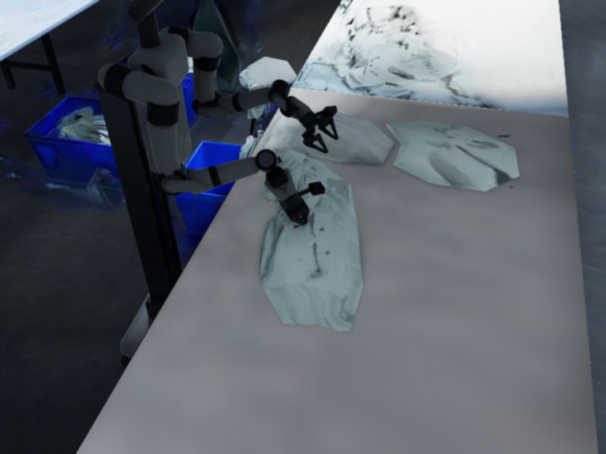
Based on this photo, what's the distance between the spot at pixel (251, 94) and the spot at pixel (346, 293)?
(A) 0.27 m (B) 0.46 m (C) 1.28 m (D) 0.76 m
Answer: (D) 0.76 m
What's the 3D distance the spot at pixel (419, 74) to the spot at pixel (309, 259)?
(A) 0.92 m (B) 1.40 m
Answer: (B) 1.40 m
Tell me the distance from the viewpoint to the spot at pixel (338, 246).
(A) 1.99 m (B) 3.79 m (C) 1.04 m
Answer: (A) 1.99 m
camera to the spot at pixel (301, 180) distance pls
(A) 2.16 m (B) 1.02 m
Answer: (A) 2.16 m
